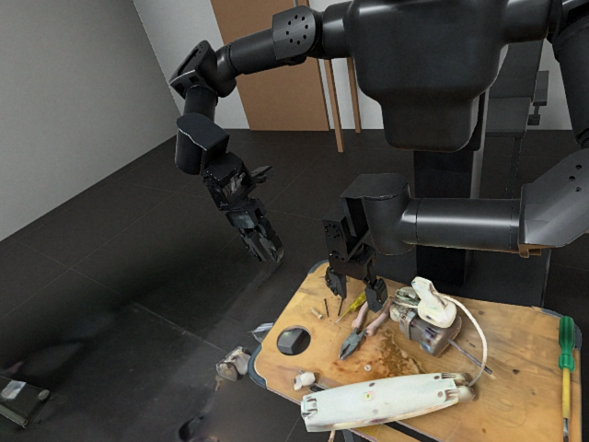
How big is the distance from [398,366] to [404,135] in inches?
18.79

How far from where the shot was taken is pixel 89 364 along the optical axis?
5.060 ft

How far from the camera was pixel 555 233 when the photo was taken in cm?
39.4

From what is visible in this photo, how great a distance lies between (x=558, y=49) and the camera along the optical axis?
1.621ft

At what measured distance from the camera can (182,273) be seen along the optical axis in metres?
1.911

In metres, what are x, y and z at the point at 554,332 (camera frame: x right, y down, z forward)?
(0.509, 0.219, 0.682)

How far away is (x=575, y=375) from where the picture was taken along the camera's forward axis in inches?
24.16

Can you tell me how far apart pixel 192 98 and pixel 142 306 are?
4.283 feet

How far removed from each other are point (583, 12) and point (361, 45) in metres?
0.322

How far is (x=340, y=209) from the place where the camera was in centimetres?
62.5

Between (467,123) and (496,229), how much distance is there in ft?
1.000

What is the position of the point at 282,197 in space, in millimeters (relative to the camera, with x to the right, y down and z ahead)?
(-77, -157, 2332)

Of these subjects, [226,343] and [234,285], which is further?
[234,285]

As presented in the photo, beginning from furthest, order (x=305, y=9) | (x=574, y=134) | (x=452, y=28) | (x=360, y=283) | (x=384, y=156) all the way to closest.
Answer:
(x=384, y=156) > (x=360, y=283) > (x=305, y=9) > (x=452, y=28) > (x=574, y=134)

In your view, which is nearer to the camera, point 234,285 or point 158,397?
point 158,397

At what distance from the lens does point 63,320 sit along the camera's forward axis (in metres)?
1.817

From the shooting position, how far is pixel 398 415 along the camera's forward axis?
59.6 centimetres
